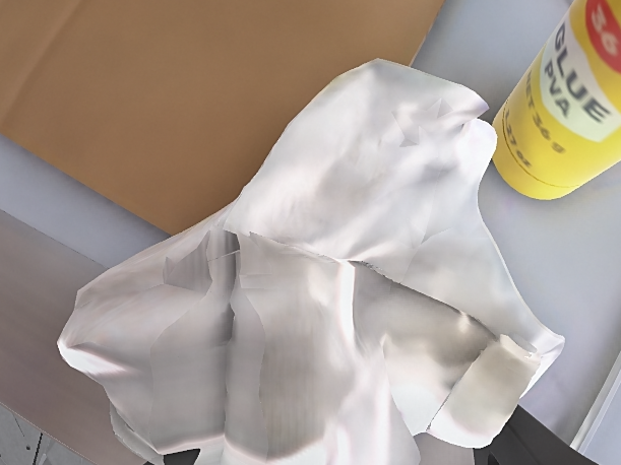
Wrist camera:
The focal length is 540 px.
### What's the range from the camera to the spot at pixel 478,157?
around 9.7 cm

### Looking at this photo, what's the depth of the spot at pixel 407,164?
around 9.8 cm

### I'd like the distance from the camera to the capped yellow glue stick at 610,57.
around 6.9 cm

